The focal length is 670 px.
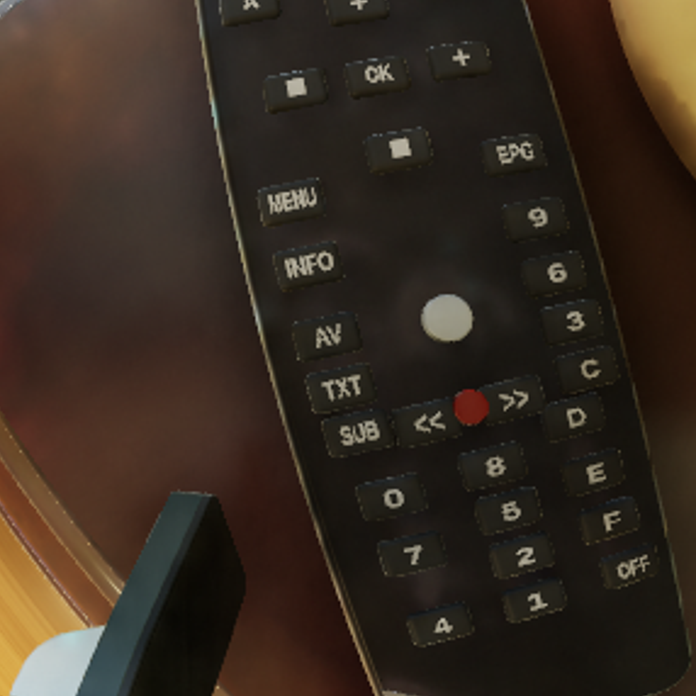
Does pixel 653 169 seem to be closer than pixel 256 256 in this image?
No

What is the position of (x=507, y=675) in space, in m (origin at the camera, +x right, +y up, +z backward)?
(0.023, -0.052, -0.095)

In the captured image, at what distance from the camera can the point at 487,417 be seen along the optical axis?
0.306 feet

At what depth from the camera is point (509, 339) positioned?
9.4cm

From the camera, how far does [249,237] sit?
0.095 m

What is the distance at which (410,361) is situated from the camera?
0.310ft

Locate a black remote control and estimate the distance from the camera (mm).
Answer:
(483, 590), 95 mm

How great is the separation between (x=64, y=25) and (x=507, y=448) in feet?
0.386

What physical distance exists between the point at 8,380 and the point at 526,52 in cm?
11.1

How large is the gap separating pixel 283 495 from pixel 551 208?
0.224ft

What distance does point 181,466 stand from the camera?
0.394 ft

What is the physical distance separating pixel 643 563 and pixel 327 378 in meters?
0.056

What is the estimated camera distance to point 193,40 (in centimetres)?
11.9

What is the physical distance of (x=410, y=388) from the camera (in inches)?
3.72

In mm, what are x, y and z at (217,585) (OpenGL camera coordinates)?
(-20, -34, -92)

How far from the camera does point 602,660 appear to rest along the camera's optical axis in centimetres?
9.5

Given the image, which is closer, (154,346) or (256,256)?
(256,256)
